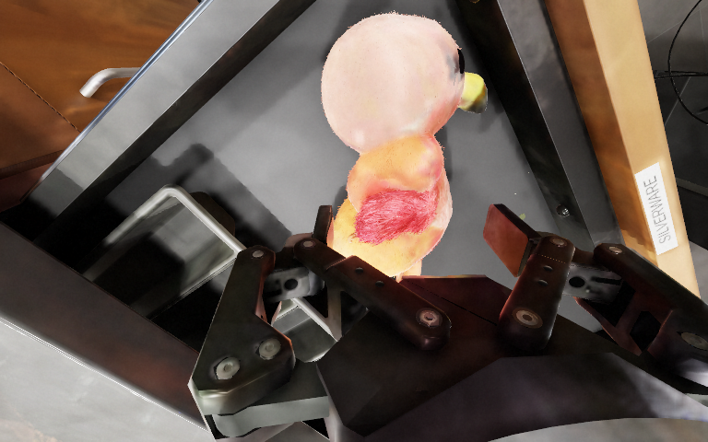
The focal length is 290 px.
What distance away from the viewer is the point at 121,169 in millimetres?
204

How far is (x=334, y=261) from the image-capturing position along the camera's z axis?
10.4cm

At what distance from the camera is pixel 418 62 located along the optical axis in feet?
0.47

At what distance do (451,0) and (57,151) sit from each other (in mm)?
311

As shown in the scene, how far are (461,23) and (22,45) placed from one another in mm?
367

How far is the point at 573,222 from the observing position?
221mm

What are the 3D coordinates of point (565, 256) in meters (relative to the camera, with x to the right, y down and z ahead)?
(0.077, 0.013, 0.107)

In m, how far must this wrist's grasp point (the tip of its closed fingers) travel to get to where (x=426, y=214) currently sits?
0.01

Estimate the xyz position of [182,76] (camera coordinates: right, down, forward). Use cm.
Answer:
(-9.2, -7.7, 15.6)

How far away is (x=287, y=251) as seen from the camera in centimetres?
12.0

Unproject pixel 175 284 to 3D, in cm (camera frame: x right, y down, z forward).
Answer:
(-15.4, 5.5, 25.2)

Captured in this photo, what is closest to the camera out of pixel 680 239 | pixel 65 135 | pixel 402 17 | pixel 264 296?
pixel 264 296

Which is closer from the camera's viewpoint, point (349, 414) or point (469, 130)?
point (349, 414)

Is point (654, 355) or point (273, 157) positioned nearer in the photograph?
point (654, 355)

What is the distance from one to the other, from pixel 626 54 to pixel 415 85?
95 millimetres

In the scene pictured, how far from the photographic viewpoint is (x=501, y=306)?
0.289ft

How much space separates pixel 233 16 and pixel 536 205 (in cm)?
25.8

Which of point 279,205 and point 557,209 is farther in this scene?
point 279,205

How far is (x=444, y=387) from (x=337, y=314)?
4.4 centimetres

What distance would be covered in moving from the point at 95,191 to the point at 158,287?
10.7 centimetres

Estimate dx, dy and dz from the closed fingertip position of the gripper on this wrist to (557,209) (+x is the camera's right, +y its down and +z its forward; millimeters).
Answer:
(114, -1, 36)

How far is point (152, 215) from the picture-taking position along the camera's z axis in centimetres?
21.3

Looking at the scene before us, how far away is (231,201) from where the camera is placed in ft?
0.80

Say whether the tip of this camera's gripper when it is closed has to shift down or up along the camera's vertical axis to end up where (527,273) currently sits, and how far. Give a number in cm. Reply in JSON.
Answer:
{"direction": "down", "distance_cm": 2.4}

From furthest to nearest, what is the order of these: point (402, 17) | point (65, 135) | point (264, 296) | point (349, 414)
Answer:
point (65, 135) > point (402, 17) > point (264, 296) > point (349, 414)

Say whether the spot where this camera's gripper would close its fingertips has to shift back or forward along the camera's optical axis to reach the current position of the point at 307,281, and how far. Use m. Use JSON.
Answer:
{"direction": "back", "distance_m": 0.057}

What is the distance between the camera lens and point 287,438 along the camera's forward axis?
9.39 inches
